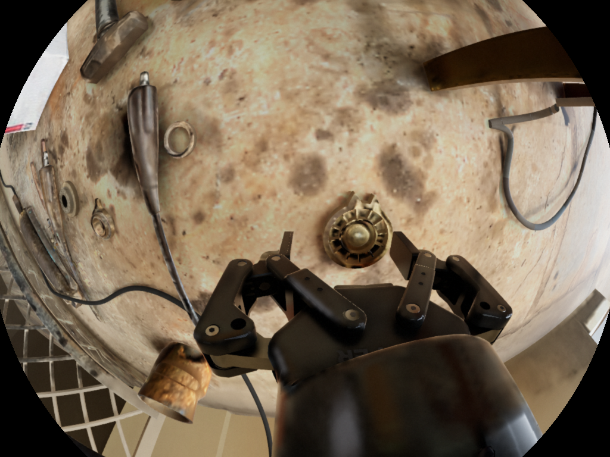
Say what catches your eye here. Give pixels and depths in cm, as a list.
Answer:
- thick dark brown block (68, 285): 23.6 cm
- grey cable (524, 118): 12.6 cm
- black cable (115, 294): 23.1 cm
- metal grille (137, 403): 27.2 cm
- round vaned cap (360, 240): 19.6 cm

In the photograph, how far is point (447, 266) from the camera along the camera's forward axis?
11.2cm

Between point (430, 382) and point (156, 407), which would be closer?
point (430, 382)

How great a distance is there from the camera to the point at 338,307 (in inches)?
2.99

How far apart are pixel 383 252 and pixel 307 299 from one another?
0.137 metres

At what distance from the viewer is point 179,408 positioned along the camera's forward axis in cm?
17.6

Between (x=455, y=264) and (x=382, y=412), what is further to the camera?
(x=455, y=264)

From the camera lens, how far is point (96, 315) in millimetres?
283

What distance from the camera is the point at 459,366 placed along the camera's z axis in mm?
29

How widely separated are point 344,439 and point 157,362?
0.370 metres

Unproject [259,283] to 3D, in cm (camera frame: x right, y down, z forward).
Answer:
(-2.4, 3.0, 11.3)

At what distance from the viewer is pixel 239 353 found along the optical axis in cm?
6.9

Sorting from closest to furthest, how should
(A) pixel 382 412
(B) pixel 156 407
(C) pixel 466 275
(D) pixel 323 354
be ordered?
(A) pixel 382 412 → (D) pixel 323 354 → (C) pixel 466 275 → (B) pixel 156 407

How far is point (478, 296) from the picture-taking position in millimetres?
77

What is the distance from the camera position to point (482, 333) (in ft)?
0.217

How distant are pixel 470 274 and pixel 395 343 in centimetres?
6.7

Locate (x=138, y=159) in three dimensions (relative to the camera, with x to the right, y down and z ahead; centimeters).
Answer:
(-15.0, -6.3, 14.9)

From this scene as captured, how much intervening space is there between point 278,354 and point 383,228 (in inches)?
6.51
